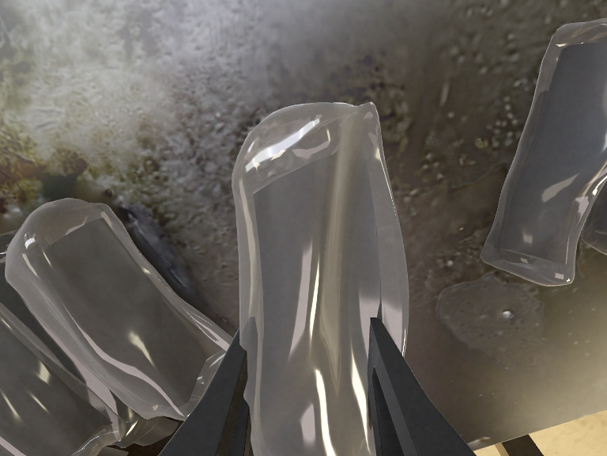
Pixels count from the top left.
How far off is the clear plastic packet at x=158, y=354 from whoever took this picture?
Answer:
Estimated at 20.7 centimeters.
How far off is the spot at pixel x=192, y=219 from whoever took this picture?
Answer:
Estimated at 23.7 centimeters.
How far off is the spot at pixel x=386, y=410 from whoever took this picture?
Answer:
Estimated at 10.6 centimeters.
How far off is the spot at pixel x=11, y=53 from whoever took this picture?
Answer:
Estimated at 20.9 centimeters.
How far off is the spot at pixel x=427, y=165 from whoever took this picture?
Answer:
Estimated at 22.6 centimeters.
